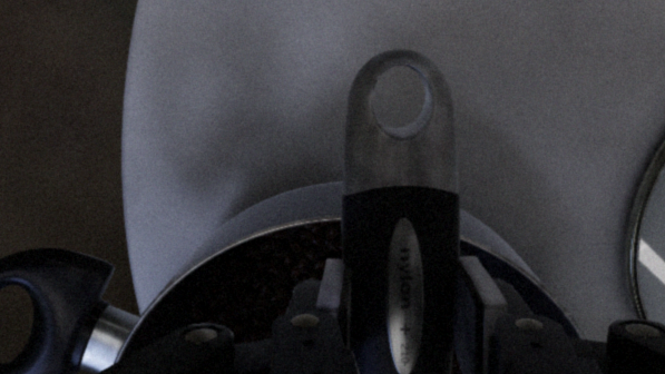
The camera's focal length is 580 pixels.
Please tell me the depth of the cooking spoon at (x=394, y=283) as seen from the camera.

13.5 cm

Distance from camera to the spot at (x=522, y=80) minus distance to the spot at (x=349, y=187): what is it?

19.7 cm

How far does the coffee beans at (x=312, y=242) lie from the point of view of this shot?

35.7 cm

What's the spatial distance between the coffee beans at (x=312, y=242) and the spot at (x=638, y=355)?

27.1 cm

The cooking spoon at (x=394, y=283) to the spot at (x=487, y=91), how far?

23.2 cm

Would the spot at (x=11, y=102) be more than 74 cm from the camera in this shot? (Y/N)

Y

What's the as-the-crow-flies distance from the spot at (x=349, y=187) to the spot at (x=33, y=193)?

113.7 cm

the spot at (x=609, y=89) vs the spot at (x=638, y=355), which is further away

the spot at (x=609, y=89)

